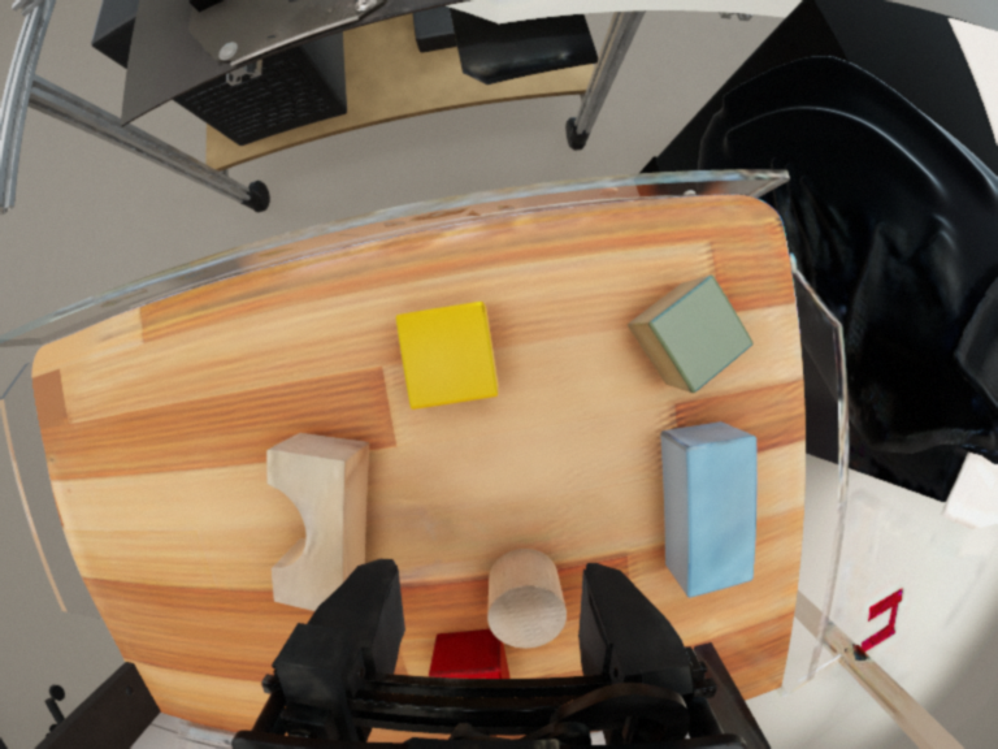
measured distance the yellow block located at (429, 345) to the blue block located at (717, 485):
0.109 metres
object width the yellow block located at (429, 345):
0.028 metres
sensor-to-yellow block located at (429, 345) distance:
0.145 metres
